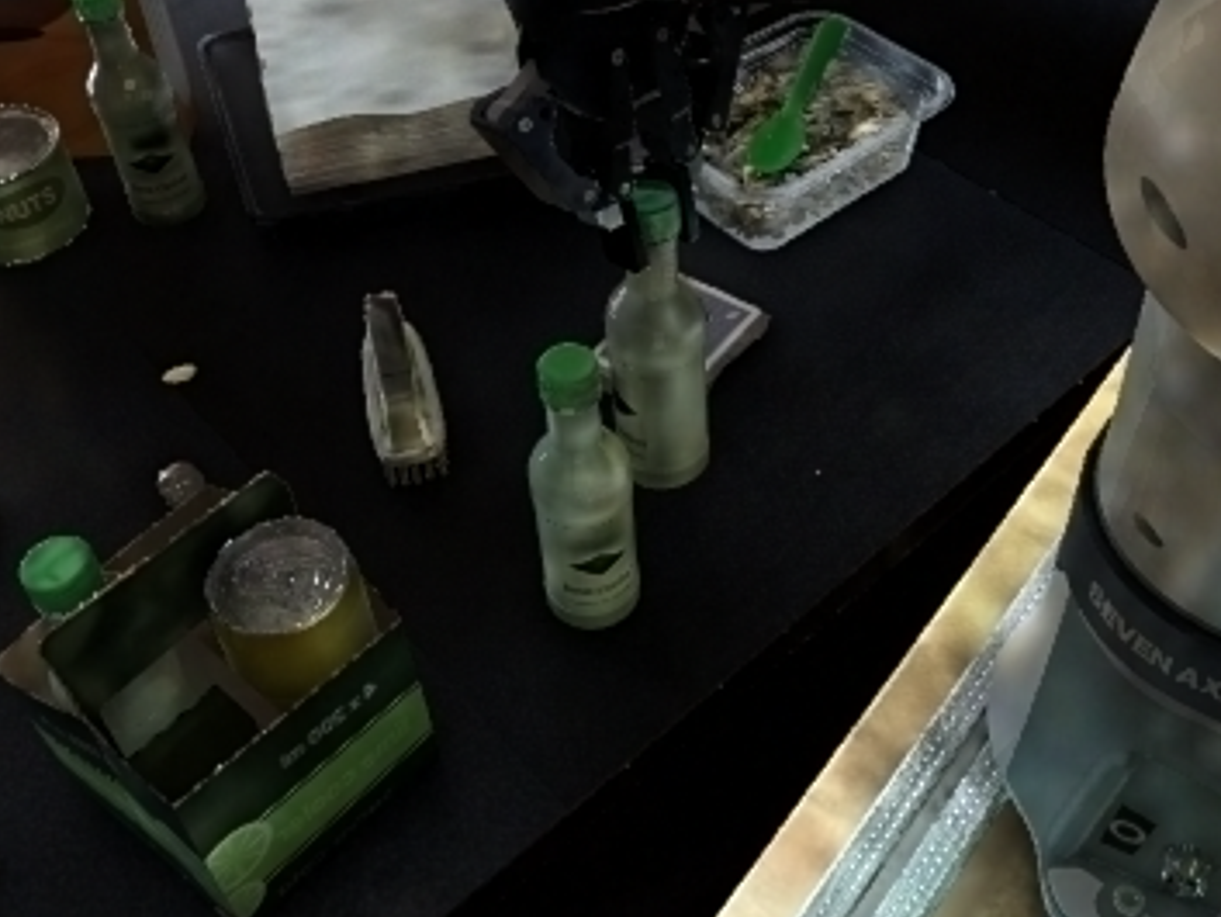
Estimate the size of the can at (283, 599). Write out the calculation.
Physical span ≈ 6.5 cm
Edges: (234, 540), (339, 667)
Span in the image = √((339 − 234)² + (667 − 540)²) = 165 px
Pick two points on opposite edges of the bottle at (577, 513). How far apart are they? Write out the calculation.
Physical span ≈ 4.5 cm
Edges: (536, 520), (632, 504)
Span in the image = √((632 − 536)² + (520 − 504)²) = 97 px
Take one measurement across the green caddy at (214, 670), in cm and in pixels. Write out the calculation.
Physical span ≈ 16.0 cm
Edges: (115, 553), (356, 836)
Span in the image = √((356 − 115)² + (836 − 553)²) = 372 px
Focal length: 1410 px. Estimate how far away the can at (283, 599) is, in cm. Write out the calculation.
Distance = focal length × physical span ÷ span in the image = 1410 × 6.5 ÷ 165 = 55.5 cm
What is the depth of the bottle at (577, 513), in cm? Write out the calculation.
Distance = focal length × physical span ÷ span in the image = 1410 × 4.5 ÷ 97 = 65.4 cm
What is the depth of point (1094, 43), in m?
1.054
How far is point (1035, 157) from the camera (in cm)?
95.8
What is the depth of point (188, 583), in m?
0.554
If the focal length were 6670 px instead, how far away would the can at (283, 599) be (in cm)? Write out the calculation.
Distance = focal length × physical span ÷ span in the image = 6670 × 6.5 ÷ 165 = 262.8 cm
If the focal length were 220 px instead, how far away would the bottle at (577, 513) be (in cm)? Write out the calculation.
Distance = focal length × physical span ÷ span in the image = 220 × 4.5 ÷ 97 = 10.2 cm
